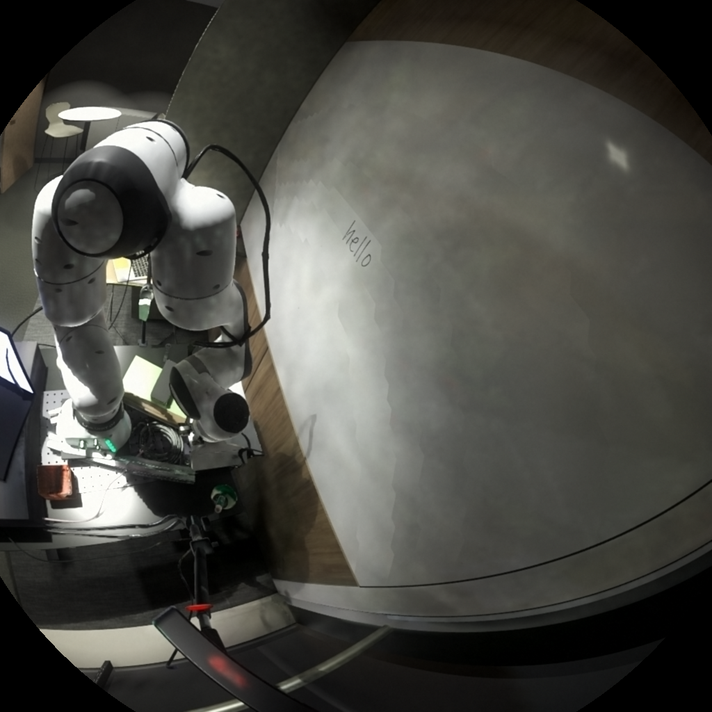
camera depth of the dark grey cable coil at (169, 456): 628 millimetres
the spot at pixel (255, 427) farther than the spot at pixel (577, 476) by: 911 millimetres
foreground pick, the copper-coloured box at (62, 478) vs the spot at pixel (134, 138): The spot at pixel (134, 138)
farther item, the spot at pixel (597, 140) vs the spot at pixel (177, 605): The spot at pixel (177, 605)
